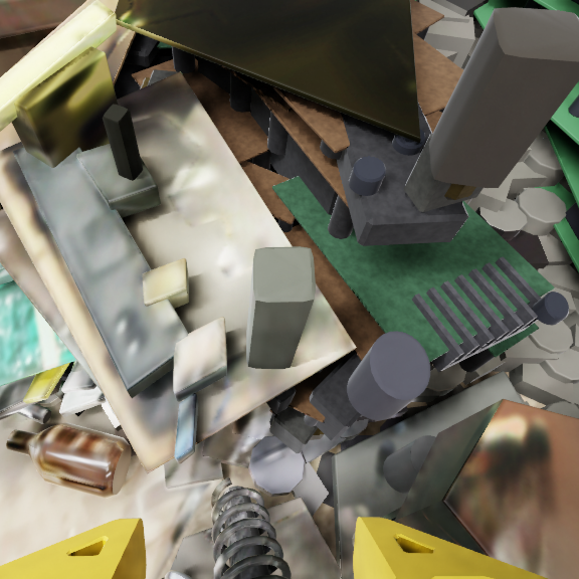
Please estimate the real-world length of the brown bottle, taking its longest visible dimension. (Unit: cm) Tell me briefly.

Best guess, 6.3 cm.

Can you tell how far the brown bottle is from the camera in cm? Tell me briefly.

It's about 21.1 cm away.

